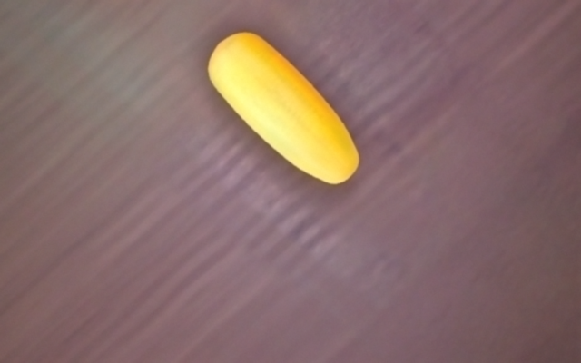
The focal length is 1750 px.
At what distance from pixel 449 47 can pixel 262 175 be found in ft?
0.198

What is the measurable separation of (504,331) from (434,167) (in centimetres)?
4.7

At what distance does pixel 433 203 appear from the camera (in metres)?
0.460

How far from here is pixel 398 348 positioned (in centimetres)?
45.5

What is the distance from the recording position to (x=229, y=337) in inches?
17.93

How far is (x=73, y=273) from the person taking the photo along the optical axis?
0.457m

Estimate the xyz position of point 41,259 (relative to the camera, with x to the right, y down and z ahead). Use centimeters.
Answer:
(-6.5, 2.0, 45.8)

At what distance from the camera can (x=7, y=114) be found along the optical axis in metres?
0.462

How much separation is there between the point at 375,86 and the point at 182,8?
0.182 feet

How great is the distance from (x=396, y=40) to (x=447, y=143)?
3.1 cm

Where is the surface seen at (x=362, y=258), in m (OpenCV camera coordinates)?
(0.019, 0.020, 0.458)

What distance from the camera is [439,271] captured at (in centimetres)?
45.8

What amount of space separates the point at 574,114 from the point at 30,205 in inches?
5.73

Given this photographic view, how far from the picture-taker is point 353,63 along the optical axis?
46.4 cm

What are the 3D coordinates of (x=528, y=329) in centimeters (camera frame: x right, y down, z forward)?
(6.2, 3.9, 45.6)

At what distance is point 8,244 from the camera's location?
0.458 m

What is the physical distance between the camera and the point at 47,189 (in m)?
0.460

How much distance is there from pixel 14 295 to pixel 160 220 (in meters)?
0.043
